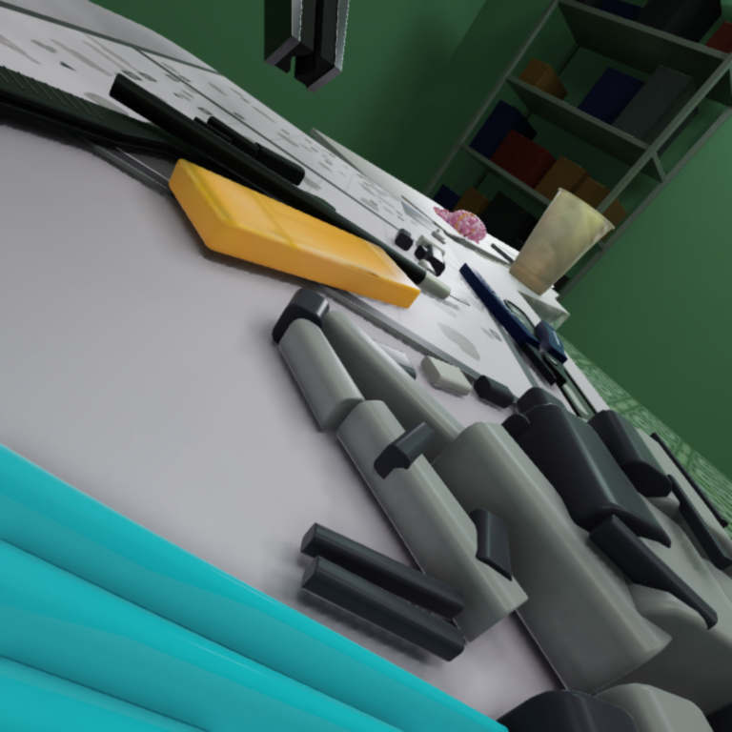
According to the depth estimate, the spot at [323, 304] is 103 millimeters from the camera.
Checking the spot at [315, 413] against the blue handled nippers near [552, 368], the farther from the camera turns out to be the blue handled nippers near [552, 368].
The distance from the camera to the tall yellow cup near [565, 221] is 959 millimeters.
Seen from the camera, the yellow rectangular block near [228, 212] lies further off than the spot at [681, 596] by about 48 millimeters.
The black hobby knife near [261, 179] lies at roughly 158 millimeters from the camera.
